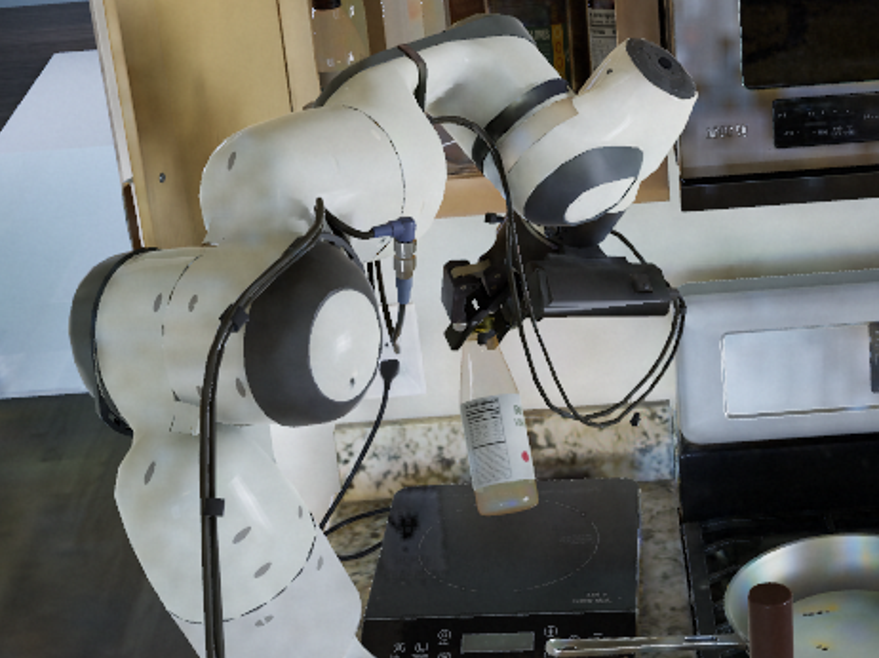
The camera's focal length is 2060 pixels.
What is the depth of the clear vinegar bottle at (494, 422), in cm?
179.4
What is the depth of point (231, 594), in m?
1.278
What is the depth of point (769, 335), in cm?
232.6
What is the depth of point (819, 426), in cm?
234.8
